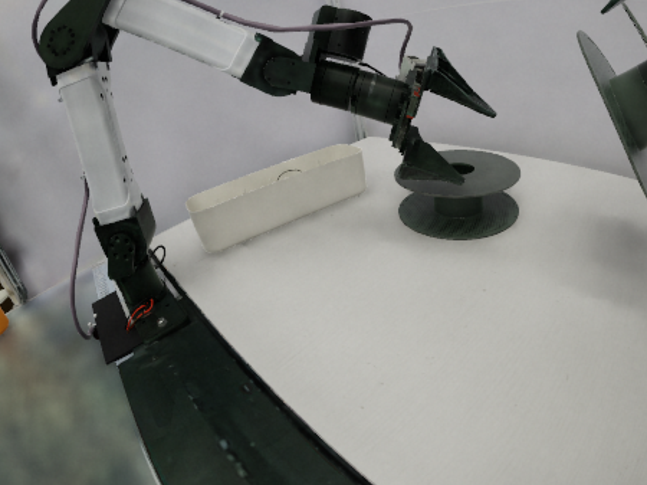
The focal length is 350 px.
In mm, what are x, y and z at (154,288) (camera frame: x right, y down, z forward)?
(-235, 65, 440)

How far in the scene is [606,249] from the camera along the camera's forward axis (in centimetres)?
35.6

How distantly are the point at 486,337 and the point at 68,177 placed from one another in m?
0.786

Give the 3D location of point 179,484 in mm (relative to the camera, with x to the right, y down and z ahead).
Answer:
(-113, 199, 217)

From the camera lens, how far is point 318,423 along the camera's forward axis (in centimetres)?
26.1

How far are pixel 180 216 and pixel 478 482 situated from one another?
789 millimetres

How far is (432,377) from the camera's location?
279 millimetres

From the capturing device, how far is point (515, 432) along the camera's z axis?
21.2 centimetres

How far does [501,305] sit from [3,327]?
807 millimetres

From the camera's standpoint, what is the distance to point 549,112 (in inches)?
24.24

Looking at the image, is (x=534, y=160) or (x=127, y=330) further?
(x=534, y=160)

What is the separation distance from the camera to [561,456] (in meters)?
0.180

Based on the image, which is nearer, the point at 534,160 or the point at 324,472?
the point at 324,472

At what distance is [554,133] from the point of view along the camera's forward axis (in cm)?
63.0

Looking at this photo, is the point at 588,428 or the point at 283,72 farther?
the point at 283,72

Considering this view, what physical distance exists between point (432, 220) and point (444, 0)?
574 mm

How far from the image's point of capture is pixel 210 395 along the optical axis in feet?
1.003
